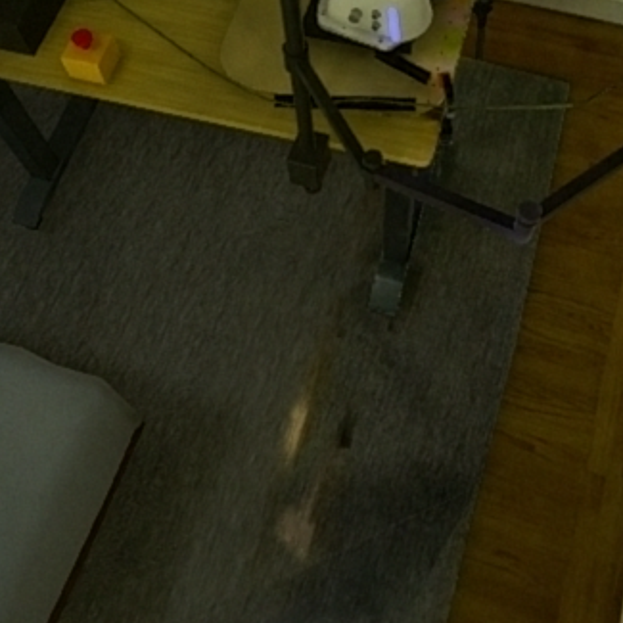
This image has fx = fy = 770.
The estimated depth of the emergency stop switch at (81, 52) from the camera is 1.46 m.
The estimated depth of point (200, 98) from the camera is 1.48 m.
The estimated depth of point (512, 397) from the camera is 2.03 m.
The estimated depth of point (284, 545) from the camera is 1.93 m.
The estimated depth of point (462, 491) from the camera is 1.94 m.
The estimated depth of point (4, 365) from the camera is 1.57 m.
